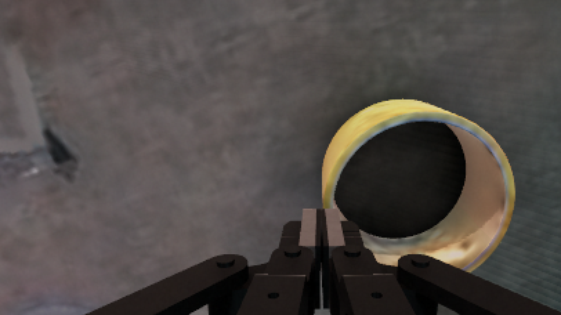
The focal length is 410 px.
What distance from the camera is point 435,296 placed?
9.5 centimetres

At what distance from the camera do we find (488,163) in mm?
182

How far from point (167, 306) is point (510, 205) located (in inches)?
5.96

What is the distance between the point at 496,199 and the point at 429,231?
2.16 inches

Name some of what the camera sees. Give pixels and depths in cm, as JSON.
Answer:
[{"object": "yellow tape roll", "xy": [464, 245], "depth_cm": 19.3}]

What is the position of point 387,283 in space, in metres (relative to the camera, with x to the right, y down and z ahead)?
(0.024, 0.028, 0.087)

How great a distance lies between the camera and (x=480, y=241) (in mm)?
184

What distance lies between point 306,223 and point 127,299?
0.064 meters

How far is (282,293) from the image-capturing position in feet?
0.280

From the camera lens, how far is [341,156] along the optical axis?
0.174 m

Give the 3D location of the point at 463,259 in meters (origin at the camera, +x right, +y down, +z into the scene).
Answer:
(0.088, 0.049, 0.186)

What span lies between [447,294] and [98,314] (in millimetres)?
79

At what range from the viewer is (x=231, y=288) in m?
0.105

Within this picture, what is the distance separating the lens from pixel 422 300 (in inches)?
4.01

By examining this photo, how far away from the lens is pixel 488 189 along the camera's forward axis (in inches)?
7.46
